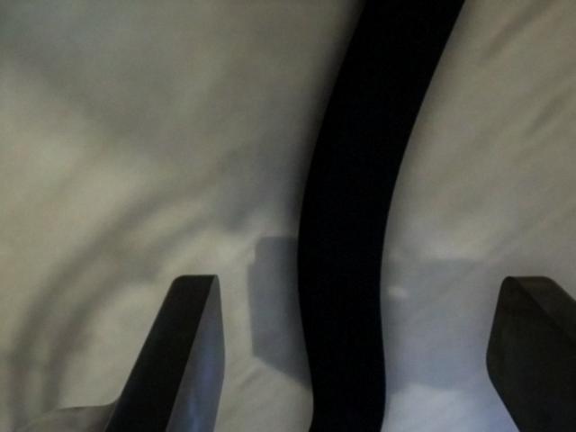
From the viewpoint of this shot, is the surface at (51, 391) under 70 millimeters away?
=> no
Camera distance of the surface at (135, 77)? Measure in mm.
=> Its depth is about 82 millimeters.
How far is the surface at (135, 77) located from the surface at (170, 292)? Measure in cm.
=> Roughly 4.3 centimeters.
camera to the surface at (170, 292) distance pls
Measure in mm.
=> Its depth is about 66 millimeters.
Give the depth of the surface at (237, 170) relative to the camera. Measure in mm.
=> Estimated at 88 millimeters.
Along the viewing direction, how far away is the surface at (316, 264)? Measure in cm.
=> Roughly 8.9 centimeters from the viewpoint.
